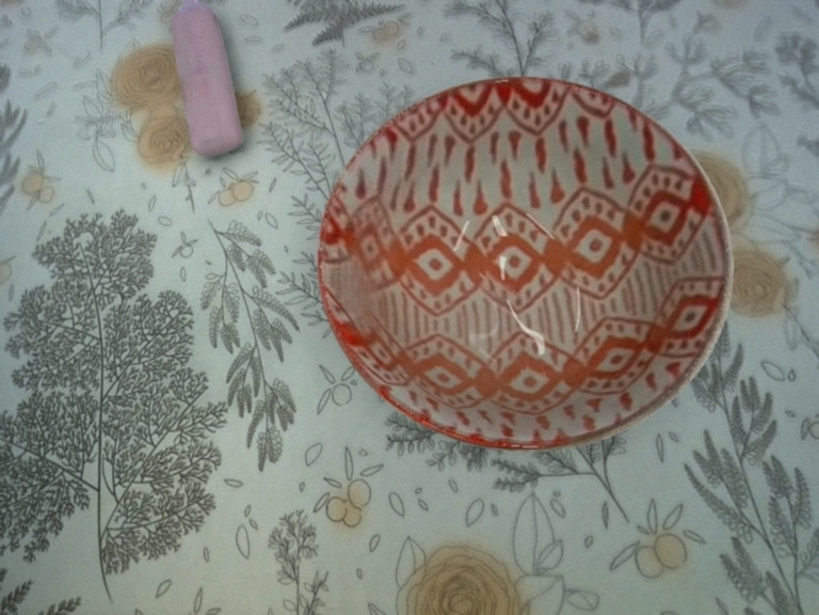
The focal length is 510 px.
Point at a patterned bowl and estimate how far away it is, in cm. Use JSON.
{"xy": [512, 194], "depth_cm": 19.6}
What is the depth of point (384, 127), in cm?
16.6
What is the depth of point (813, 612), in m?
0.161
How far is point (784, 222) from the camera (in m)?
0.202
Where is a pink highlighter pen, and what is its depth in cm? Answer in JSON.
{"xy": [198, 95], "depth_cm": 23.3}
